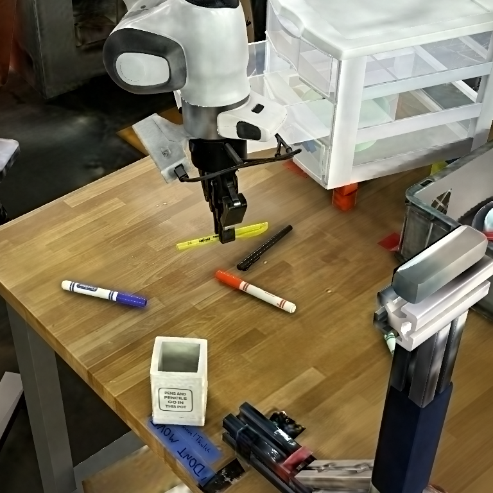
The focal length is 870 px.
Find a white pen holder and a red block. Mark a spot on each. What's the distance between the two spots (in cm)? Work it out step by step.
White pen holder: at (171, 366), depth ~ 116.2 cm
Red block: at (345, 196), depth ~ 146.1 cm
Gap across the image ~ 38.2 cm
Depth gap = 146.1 - 116.2 = 29.9 cm
Total distance = sqrt(gap across the image**2 + depth gap**2) = sqrt(38.2**2 + 29.9**2) = 48.5 cm
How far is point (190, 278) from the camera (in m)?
1.363
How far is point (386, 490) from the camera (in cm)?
87.5
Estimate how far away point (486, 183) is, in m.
1.442
